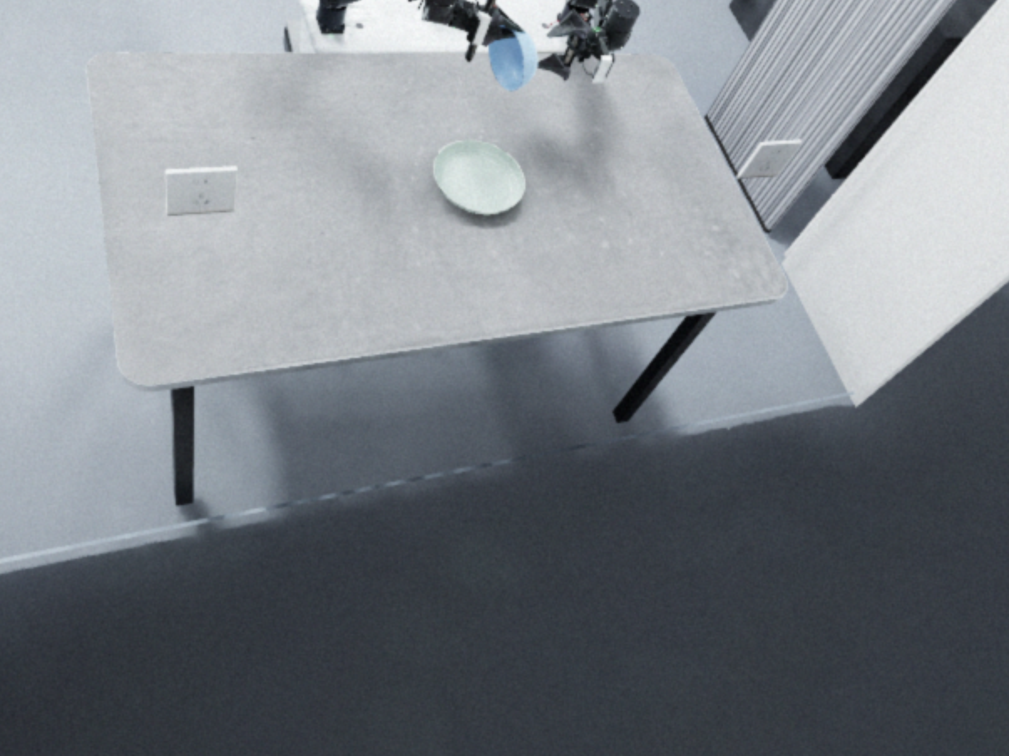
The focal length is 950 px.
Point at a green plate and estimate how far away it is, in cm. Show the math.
Pixel: (482, 169)
Edges: (435, 177), (523, 177)
Span in pixels = 523 - 435 = 88 px
Real span: about 19.2 cm
Distance = focal length * real span / span in pixels = 950 * 19.2 / 88 = 207.3 cm
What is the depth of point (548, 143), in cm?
214.8
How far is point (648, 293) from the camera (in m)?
2.00
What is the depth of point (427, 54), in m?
2.19
